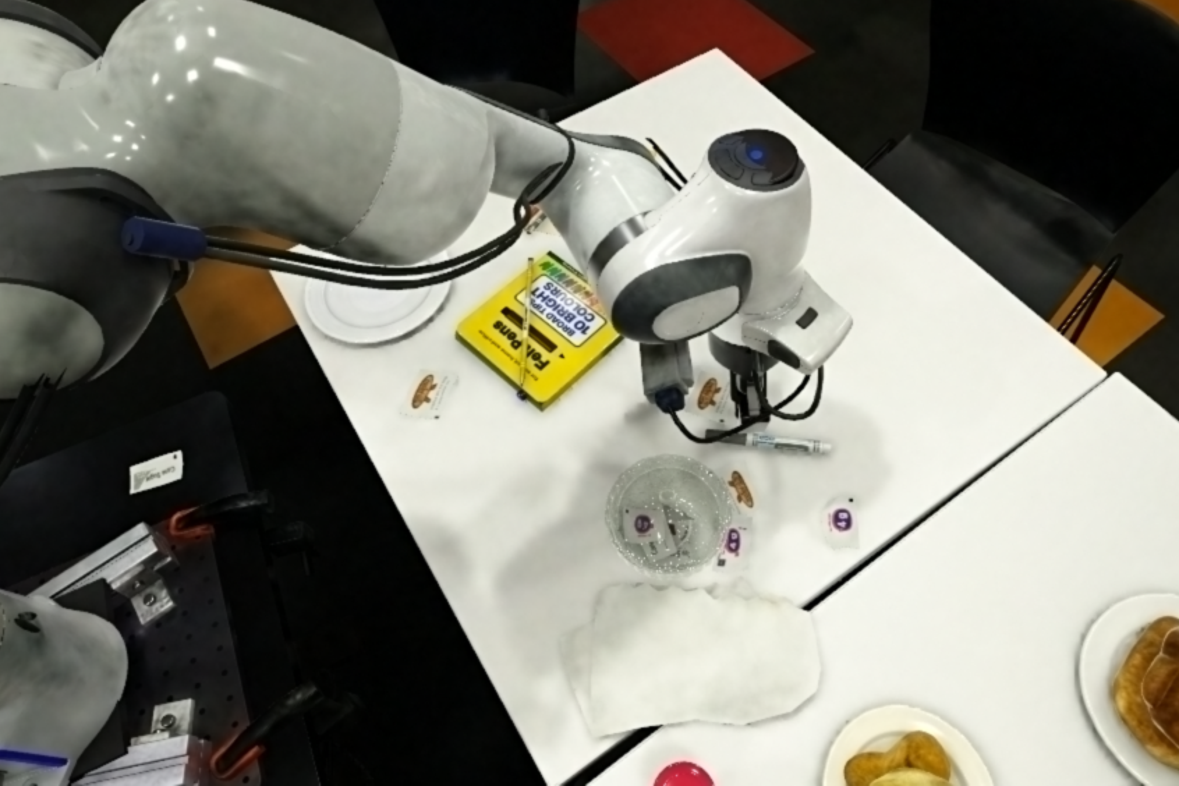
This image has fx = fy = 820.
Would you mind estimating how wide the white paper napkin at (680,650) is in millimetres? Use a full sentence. The physical width of the white paper napkin at (680,650) comes out to 117 mm.
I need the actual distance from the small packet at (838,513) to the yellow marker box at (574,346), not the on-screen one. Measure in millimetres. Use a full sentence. Measured in 3D, the distance from the small packet at (838,513) to the yellow marker box at (574,346) is 357 mm.
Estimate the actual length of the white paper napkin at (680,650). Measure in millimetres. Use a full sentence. The maximum extent of the white paper napkin at (680,650) is roughly 244 mm.
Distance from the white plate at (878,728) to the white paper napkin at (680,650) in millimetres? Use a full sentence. The 3D distance between the white paper napkin at (680,650) and the white plate at (878,728) comes to 191 mm.
